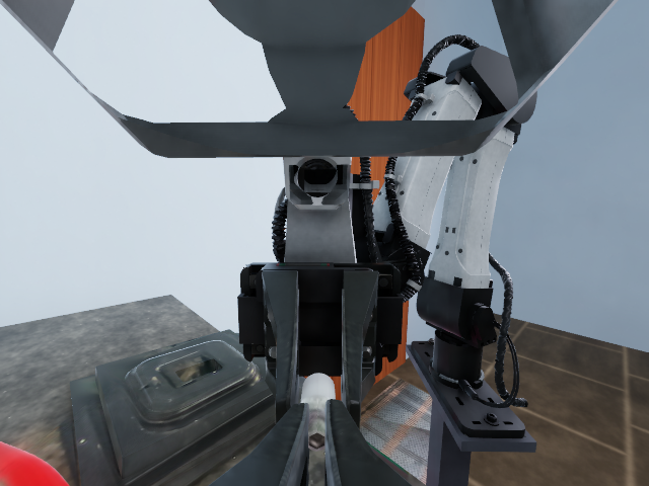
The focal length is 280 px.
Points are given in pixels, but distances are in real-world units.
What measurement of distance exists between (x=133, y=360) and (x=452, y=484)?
1.645ft

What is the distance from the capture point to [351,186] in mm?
250

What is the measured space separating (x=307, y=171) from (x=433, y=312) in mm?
290

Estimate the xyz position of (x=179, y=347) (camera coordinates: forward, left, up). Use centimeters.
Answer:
(46.8, 23.9, -17.3)

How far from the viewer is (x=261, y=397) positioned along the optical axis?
1.190 feet

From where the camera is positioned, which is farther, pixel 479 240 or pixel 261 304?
pixel 479 240

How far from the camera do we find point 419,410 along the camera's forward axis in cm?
139.2

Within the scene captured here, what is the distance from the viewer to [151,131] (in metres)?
0.015

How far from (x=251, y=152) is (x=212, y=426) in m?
0.391

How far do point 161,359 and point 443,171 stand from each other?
1.475ft

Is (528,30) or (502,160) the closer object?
(528,30)

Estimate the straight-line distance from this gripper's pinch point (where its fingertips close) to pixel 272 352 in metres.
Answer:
0.073

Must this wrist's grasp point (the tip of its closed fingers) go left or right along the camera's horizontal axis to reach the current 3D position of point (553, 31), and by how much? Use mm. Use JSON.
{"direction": "right", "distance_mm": 18}

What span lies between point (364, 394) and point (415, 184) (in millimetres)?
215

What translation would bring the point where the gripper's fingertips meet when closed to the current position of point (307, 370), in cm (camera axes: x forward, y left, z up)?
(8.6, 0.8, -2.3)

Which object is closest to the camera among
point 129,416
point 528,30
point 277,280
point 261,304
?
point 528,30

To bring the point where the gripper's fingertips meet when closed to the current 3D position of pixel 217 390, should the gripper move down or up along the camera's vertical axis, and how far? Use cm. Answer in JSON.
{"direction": "down", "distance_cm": 12.9}

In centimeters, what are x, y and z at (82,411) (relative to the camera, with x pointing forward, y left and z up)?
(35.0, 29.9, -20.9)

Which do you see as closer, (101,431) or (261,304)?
(261,304)

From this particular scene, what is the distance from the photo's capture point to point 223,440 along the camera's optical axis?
1.019 ft

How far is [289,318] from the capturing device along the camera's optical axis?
130 mm

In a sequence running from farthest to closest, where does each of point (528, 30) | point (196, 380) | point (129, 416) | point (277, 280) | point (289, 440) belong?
1. point (196, 380)
2. point (129, 416)
3. point (277, 280)
4. point (289, 440)
5. point (528, 30)

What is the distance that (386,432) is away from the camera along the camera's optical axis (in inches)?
49.47

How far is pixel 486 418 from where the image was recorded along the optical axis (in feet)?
1.045

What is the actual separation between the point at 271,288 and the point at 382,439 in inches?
54.30

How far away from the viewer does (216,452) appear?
0.995 ft

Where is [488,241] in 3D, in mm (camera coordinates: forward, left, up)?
(360, -208, 2)
